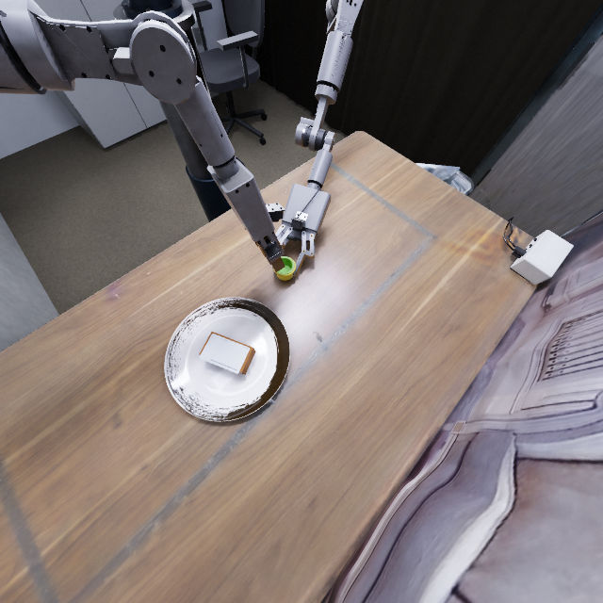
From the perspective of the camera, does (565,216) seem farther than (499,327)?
Yes

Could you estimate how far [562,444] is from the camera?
0.848 ft

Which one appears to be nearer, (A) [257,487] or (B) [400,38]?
(A) [257,487]

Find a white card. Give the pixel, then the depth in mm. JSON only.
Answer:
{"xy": [232, 352], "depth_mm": 484}

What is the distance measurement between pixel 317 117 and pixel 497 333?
662mm

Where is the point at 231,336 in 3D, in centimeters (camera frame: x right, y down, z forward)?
(-15.7, 7.9, 53.7)

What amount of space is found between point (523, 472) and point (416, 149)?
6.971ft

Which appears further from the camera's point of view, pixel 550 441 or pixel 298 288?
pixel 298 288

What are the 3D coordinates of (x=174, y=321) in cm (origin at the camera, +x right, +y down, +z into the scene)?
(-29.2, 4.7, 55.2)

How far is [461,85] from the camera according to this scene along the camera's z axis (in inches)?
55.80

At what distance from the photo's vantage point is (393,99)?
172.4 cm

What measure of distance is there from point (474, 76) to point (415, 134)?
16.66 inches

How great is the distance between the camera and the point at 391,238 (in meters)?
0.67

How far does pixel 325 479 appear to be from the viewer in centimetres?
43.8

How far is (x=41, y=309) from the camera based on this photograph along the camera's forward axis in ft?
4.39

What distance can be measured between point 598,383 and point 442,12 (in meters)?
1.99

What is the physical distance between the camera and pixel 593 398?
0.885ft

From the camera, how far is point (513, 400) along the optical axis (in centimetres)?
37.9
